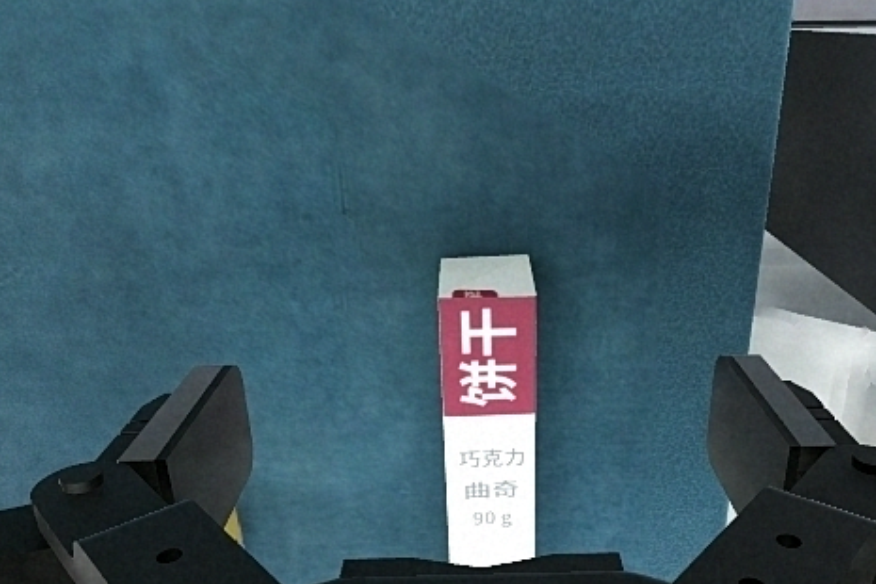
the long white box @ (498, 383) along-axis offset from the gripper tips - 18.3 centimetres.
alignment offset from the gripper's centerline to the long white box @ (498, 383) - 0.8 centimetres right / 7.9 centimetres down.
